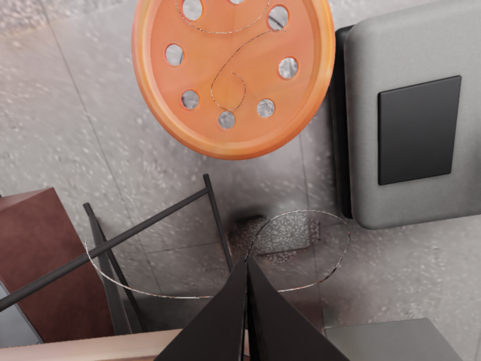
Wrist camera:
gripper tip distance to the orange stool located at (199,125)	26.7cm
